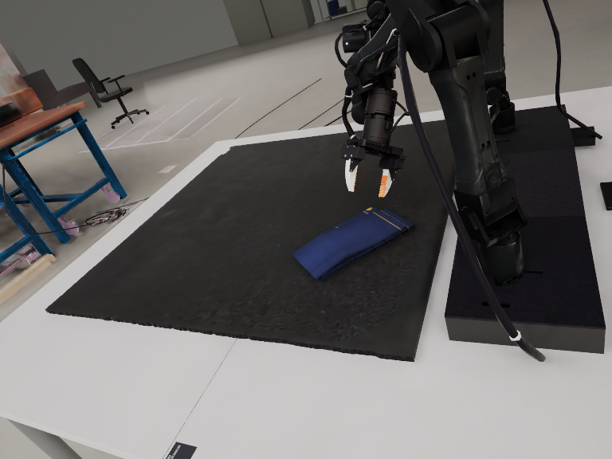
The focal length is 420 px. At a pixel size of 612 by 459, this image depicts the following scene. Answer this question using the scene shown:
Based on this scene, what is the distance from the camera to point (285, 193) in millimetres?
1300

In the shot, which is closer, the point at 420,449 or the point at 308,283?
the point at 420,449

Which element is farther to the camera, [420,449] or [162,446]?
[162,446]

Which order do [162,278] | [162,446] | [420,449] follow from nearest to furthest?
[420,449] < [162,446] < [162,278]

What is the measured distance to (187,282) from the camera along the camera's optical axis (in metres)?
1.045

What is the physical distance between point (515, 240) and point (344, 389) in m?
0.363

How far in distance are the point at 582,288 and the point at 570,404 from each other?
0.176 meters

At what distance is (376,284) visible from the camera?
2.745 feet

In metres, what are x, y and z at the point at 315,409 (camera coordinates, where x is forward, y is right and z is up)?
(0.659, 0.014, -0.284)

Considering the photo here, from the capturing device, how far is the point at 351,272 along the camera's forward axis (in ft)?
2.919

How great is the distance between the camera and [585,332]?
587 mm

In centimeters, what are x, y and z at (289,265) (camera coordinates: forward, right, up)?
(97.7, -3.8, -8.5)

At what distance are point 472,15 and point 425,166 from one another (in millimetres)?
641

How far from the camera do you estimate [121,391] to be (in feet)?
2.679

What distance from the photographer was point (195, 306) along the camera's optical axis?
37.53 inches

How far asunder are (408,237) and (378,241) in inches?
2.67

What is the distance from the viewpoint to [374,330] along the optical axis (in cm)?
74.1

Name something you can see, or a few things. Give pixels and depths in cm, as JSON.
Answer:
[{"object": "blue trousers", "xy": [329, 256], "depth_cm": 92.0}]
